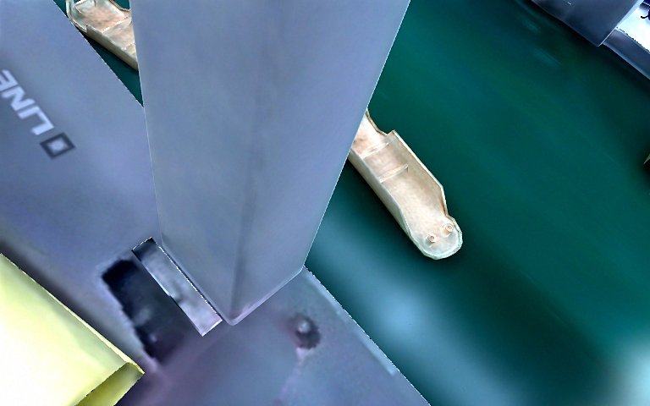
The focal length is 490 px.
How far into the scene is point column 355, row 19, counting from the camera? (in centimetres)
8.6 cm.
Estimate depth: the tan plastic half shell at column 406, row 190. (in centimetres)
25.2 cm.
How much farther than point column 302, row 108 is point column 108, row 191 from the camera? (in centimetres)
10.6 cm.
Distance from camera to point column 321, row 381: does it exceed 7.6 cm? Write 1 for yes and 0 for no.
1
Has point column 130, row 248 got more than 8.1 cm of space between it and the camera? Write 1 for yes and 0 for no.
1
